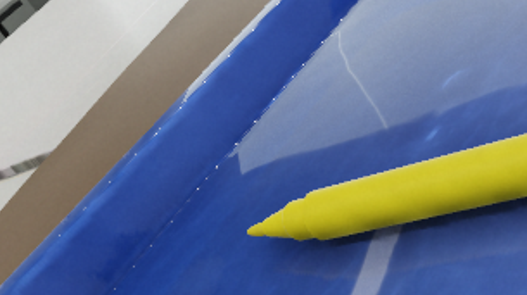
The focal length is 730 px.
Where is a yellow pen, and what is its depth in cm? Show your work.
Pixel: (520, 173)
Opposite edges: (461, 152), (473, 208)
Size in the image = sqrt((473 - 461)**2 + (208 - 152)**2) = 57 px
True size ~ 1.5 cm
Depth = focal length * true size / size in the image = 730 * 1.5 / 57 = 19.2 cm
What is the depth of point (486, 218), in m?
0.193
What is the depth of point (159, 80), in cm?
50.7
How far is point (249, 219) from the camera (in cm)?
26.9
